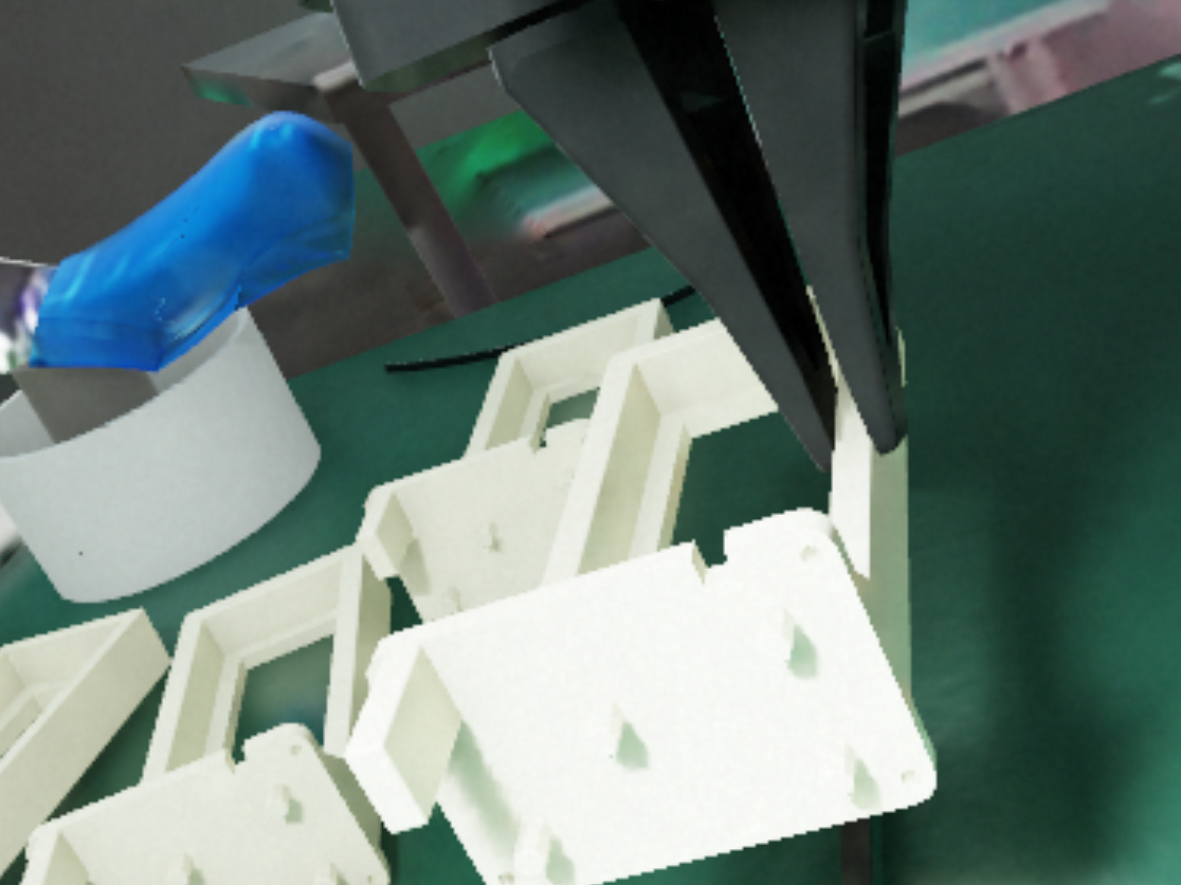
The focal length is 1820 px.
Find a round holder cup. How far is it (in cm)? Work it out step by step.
Position in the image: (182, 461)
Edges: (16, 524), (288, 388)
Apparent size = √((288 − 16)² + (524 − 388)²) = 304 px
Physical size ≈ 9.2 cm
Distance = focal length × physical size ÷ apparent size = 1820 × 9.2 ÷ 304 = 55.1 cm
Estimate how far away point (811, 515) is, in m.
0.204
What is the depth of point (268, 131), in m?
0.480
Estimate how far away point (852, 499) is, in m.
0.254
